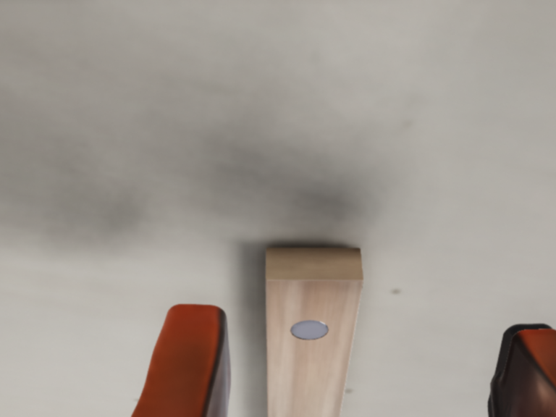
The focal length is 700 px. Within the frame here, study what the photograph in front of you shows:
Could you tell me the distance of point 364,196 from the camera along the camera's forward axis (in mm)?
120

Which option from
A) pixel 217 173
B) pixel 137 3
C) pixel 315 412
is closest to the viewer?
pixel 137 3

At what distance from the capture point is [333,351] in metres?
0.146

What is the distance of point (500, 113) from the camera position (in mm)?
106

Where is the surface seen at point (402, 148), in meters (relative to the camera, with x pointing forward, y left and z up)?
(0.111, -0.020, 0.010)

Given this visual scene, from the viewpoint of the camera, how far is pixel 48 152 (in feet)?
0.370

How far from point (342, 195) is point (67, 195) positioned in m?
0.047

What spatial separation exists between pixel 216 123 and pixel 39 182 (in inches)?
1.31

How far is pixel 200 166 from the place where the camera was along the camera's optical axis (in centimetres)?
11.5

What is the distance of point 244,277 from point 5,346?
62 millimetres

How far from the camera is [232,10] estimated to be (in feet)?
0.303

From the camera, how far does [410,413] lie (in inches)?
7.32

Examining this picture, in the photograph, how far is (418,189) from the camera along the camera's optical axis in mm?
119

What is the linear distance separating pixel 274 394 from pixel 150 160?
0.072 meters

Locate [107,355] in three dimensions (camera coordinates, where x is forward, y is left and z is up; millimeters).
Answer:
(163, 39, -34)

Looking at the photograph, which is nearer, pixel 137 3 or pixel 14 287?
pixel 137 3

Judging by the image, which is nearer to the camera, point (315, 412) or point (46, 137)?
point (46, 137)

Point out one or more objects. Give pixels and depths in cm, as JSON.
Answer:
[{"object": "wooden stick", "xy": [318, 293], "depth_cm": 13.0}]
